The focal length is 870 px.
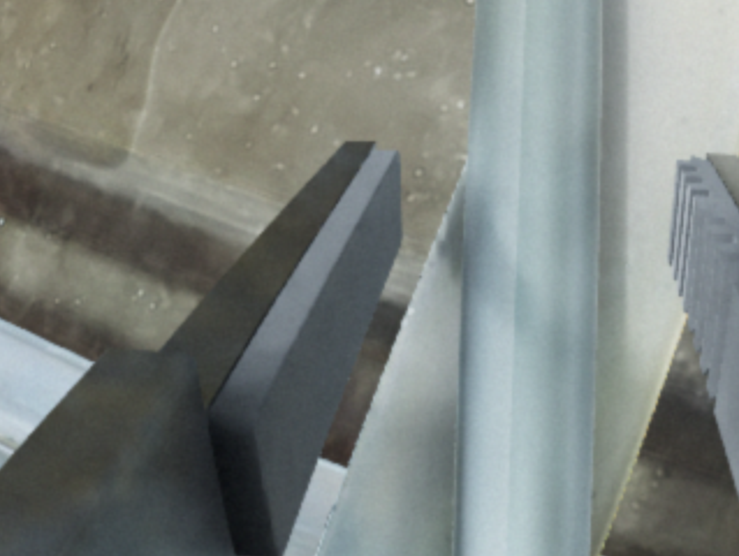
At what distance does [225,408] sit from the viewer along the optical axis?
0.050 meters

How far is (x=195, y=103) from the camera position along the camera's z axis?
558 mm

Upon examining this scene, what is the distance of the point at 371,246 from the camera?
8.3cm

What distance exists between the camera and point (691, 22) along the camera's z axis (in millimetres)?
125

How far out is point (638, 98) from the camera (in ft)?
0.408

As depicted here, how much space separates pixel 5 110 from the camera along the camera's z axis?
1.923 ft

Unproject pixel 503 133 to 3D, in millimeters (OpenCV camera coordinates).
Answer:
(17, -18, 107)

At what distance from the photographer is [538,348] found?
0.337ft

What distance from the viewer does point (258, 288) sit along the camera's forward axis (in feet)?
0.210

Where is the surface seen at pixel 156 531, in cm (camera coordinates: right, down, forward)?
(-1.1, 1.3, 4.2)

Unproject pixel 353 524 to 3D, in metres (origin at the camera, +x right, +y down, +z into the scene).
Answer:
(-0.003, 0.035, 0.121)

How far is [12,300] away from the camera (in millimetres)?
565
